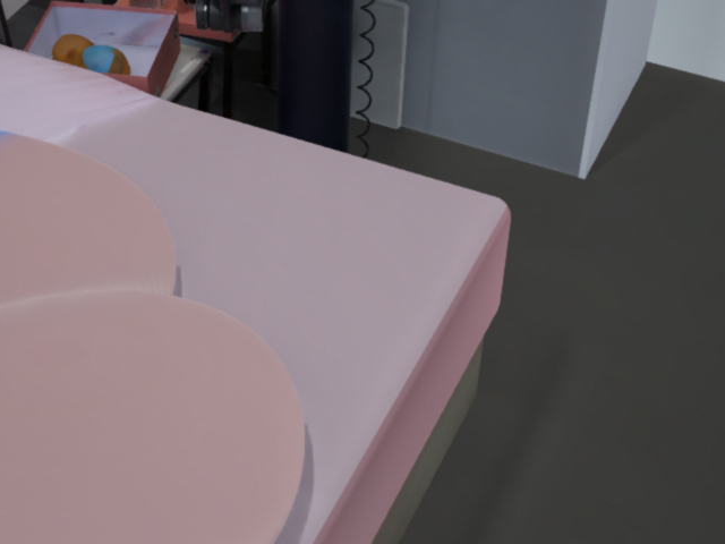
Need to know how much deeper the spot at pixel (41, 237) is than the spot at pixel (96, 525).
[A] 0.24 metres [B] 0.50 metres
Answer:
[B]
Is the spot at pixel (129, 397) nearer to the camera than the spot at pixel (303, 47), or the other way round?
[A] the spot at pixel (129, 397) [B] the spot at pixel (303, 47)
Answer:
[A]
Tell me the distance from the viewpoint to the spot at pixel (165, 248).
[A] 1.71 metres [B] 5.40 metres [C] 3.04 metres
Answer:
[C]
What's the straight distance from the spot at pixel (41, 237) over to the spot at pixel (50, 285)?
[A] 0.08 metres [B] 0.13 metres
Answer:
[B]
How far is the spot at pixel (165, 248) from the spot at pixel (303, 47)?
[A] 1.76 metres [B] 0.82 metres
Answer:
[B]
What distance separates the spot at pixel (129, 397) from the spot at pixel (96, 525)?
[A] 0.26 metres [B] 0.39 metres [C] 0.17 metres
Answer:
[A]
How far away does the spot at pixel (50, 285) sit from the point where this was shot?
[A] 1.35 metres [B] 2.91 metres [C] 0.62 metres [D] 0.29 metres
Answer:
[B]
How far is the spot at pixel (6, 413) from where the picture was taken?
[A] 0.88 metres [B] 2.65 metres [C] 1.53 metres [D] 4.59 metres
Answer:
[B]
